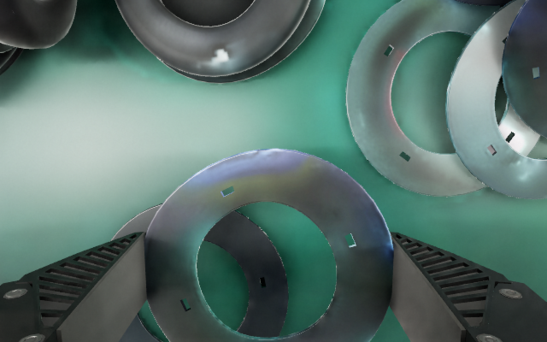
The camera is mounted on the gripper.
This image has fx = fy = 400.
The real-world distance between the surface at (352,208) and the surface at (402,173) is approximately 6 cm.
The direct distance between the surface at (80,321) and the flat ring near (371,232) works out to 10 cm.
A straight line from the surface at (391,41) to the surface at (279,57) would be 5 cm long.
The real-world distance between the surface at (366,116) and the surface at (470,165) is approximately 5 cm.
Given the flat ring near (371,232) and the surface at (470,165), the farther one from the lens is the surface at (470,165).
Comparing the surface at (352,208) with the surface at (391,41), the object at greater depth is the surface at (391,41).
The range from the camera to the surface at (366,116) is 19 cm.
